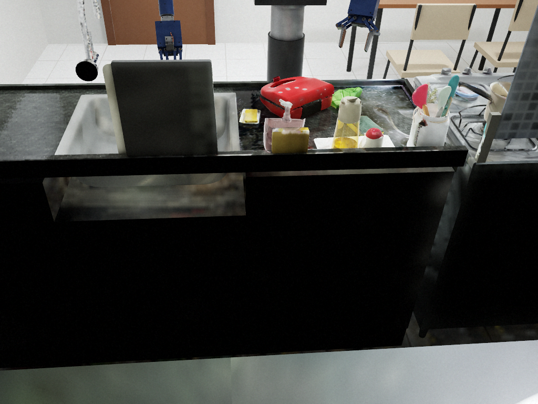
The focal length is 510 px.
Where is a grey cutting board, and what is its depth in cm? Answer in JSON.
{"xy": [162, 125], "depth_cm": 141.5}
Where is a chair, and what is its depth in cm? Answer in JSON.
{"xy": [446, 26], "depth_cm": 298.6}
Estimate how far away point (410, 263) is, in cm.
183.1
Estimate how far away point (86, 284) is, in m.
1.759
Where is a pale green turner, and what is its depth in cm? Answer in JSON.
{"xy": [442, 95], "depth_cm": 148.7}
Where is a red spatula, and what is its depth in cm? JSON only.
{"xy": [422, 97], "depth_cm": 153.4}
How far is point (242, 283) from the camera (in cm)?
182.0
